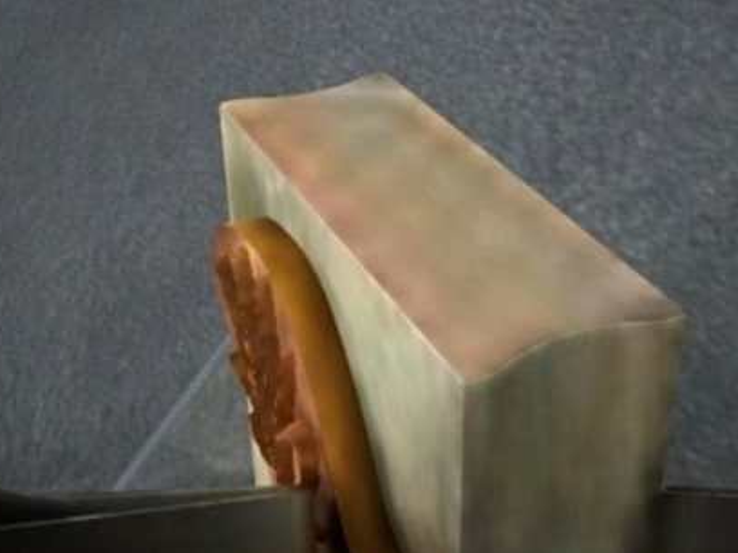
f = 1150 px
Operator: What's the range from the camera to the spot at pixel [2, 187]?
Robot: Depth: 43.3 centimetres.
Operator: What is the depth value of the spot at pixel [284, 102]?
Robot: The camera is 11.3 centimetres from the spot at pixel [284, 102].
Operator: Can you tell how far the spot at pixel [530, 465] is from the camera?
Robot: The spot at pixel [530, 465] sits about 8.3 centimetres away.
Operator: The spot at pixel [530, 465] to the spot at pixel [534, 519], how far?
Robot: ~0.6 centimetres
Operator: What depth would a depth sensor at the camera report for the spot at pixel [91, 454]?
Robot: 31.1 centimetres.
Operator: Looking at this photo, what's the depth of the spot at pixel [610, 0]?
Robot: Looks like 25.2 centimetres.
